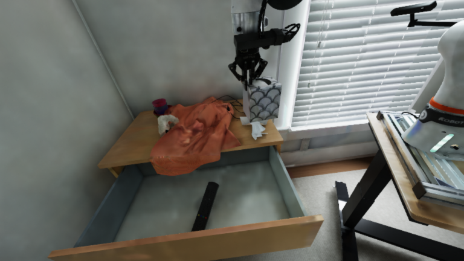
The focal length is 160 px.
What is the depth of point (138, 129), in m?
0.862
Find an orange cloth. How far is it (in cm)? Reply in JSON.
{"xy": [198, 148], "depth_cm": 65.9}
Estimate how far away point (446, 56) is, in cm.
47.6
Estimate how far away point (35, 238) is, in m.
0.500
